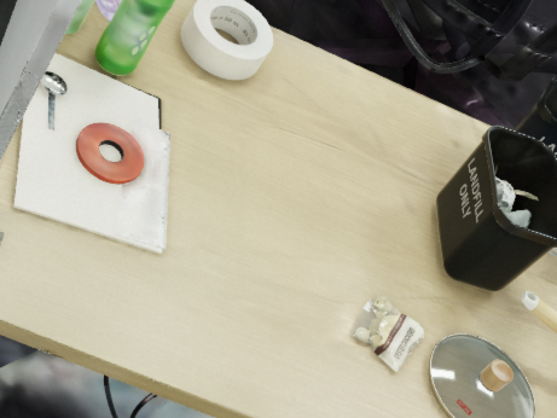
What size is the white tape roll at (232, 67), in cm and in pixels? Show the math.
Actual size ≈ 13.2 cm
Edge pixels: (190, 12), (263, 60)
Size in pixels = √((263 − 190)² + (60 − 12)²) = 87 px
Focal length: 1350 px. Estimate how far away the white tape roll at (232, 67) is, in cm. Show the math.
Distance from the camera = focal length × actual size / size in pixels = 1350 × 13.2 / 87 = 204.8 cm
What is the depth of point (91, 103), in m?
1.869
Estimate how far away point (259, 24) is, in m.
2.056
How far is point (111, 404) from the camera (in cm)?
199.5
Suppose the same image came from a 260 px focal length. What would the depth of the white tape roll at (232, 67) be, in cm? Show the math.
Distance from the camera = focal length × actual size / size in pixels = 260 × 13.2 / 87 = 39.4 cm
